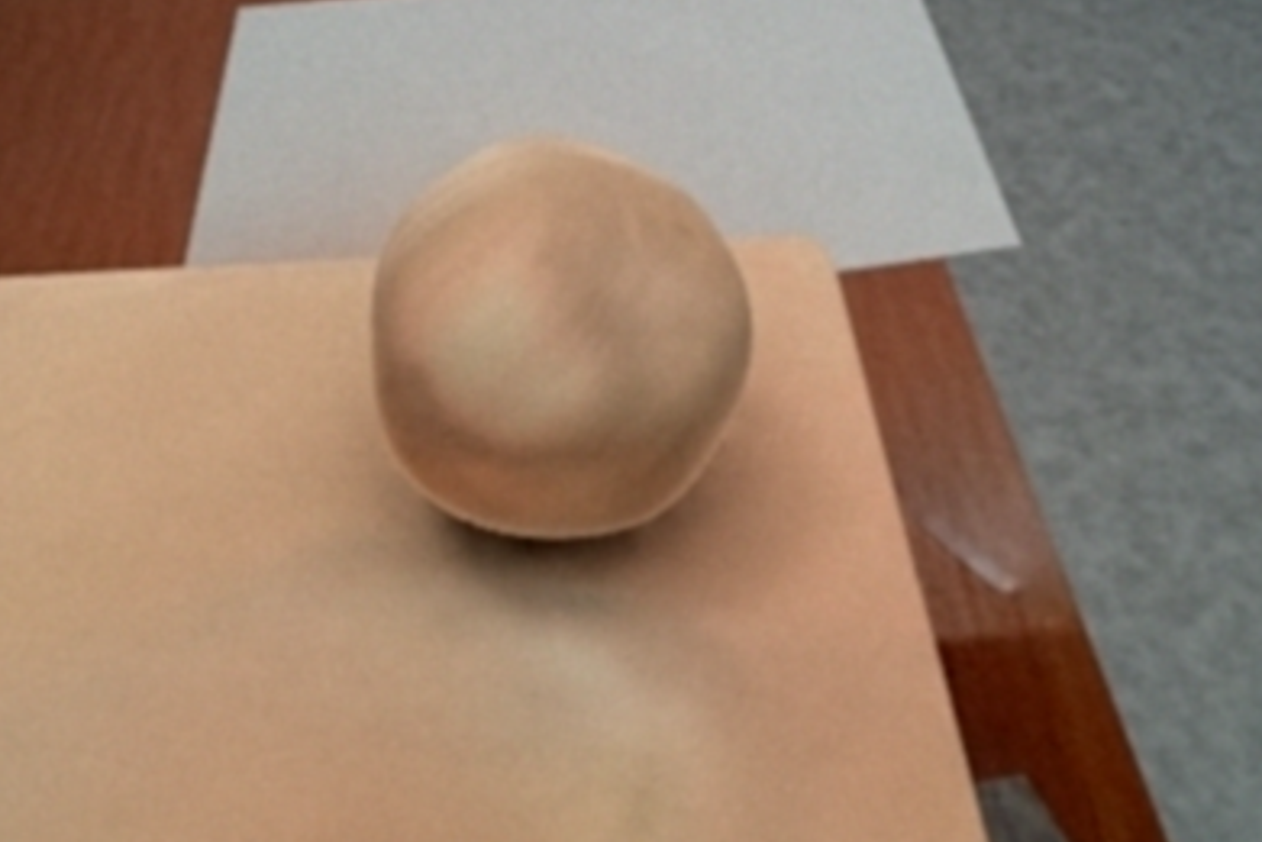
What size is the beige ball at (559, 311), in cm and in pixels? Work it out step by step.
True size ≈ 4.8 cm
Endpoints: (559, 135), (559, 534)
Apparent size = 534 - 135 = 399 px
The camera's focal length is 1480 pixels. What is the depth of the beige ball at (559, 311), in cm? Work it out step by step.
Depth = focal length · true size / apparent size = 1480 · 4.8 / 399 = 17.8 cm
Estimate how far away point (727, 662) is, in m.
0.183
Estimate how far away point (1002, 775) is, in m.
0.285
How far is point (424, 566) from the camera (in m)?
0.192
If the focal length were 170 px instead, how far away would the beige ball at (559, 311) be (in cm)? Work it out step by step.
Depth = focal length · true size / apparent size = 170 · 4.8 / 399 = 2.0 cm
